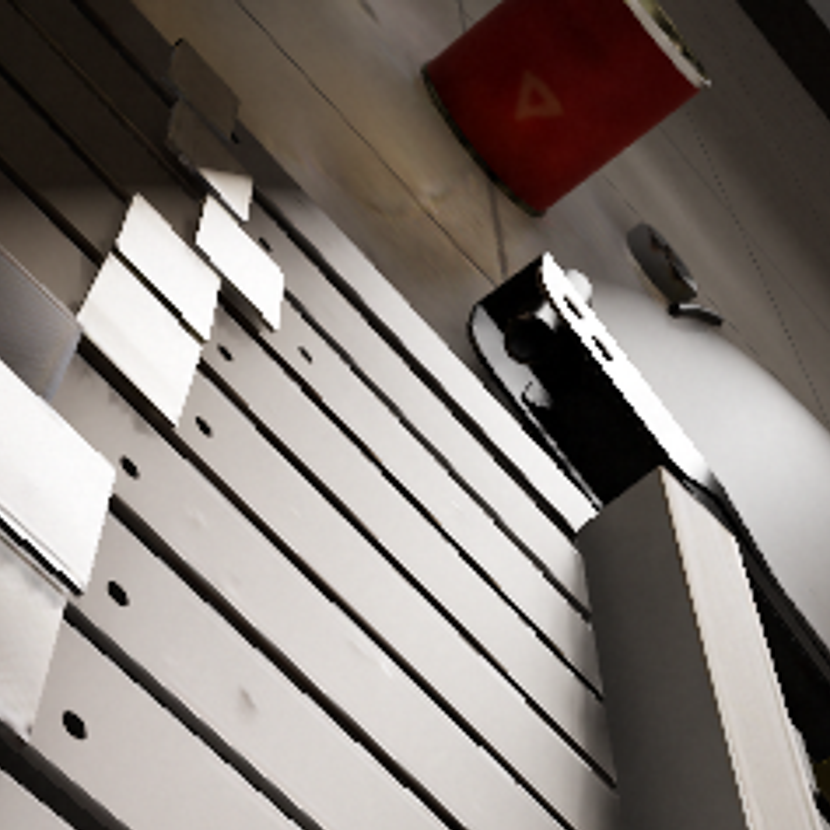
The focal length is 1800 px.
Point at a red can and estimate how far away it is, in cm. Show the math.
Position in the image: (520, 96)
Edges: (466, 153), (636, 17)
Span in pixels = √((636 − 466)² + (153 − 17)²) = 218 px
Real span ≈ 7.1 cm
Depth = focal length × real span ÷ span in pixels = 1800 × 7.1 ÷ 218 = 58.6 cm
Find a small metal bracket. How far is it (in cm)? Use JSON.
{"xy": [15, 611], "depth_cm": 18.1}
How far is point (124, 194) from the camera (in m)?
0.278
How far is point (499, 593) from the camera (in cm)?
30.5
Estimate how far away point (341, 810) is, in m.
0.214
